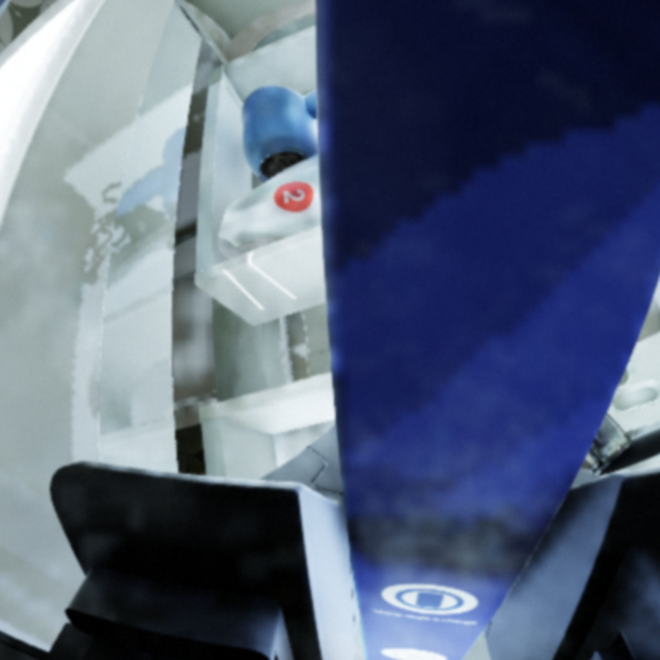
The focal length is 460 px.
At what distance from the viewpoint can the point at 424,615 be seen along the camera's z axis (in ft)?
0.224

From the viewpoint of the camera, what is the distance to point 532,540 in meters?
0.047

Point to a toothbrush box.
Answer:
(458, 395)

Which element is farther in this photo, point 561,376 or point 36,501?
point 36,501

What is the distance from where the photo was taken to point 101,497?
1.60 inches

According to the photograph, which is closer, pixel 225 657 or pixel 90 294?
pixel 225 657

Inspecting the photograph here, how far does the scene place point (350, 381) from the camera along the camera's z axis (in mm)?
38

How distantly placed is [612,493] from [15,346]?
0.190 m

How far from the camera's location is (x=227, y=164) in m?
0.423

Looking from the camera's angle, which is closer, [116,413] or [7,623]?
[7,623]

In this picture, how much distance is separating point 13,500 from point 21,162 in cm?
14.2

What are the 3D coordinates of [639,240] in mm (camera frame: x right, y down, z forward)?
(20, -6, 24)

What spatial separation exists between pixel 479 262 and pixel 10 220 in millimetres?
201

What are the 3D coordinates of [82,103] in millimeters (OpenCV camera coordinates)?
(-146, -125, 213)

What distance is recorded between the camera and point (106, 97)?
0.772 feet

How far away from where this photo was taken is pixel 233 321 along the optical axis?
18.53 inches

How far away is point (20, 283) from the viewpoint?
0.160 m

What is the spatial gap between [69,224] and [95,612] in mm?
203
